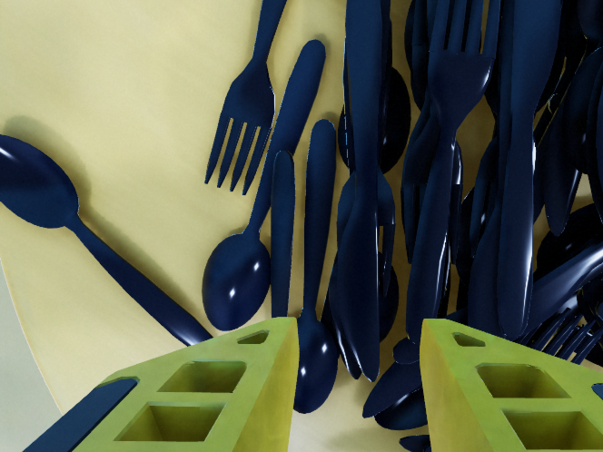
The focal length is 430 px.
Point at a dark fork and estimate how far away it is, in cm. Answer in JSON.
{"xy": [386, 220], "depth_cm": 17.2}
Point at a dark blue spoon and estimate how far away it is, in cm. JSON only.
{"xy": [237, 301], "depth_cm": 19.6}
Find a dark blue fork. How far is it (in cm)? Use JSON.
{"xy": [255, 102], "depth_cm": 19.0}
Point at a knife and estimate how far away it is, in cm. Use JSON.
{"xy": [360, 42], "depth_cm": 16.2}
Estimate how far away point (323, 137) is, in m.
0.188
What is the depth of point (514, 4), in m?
0.158
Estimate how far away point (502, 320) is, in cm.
16.7
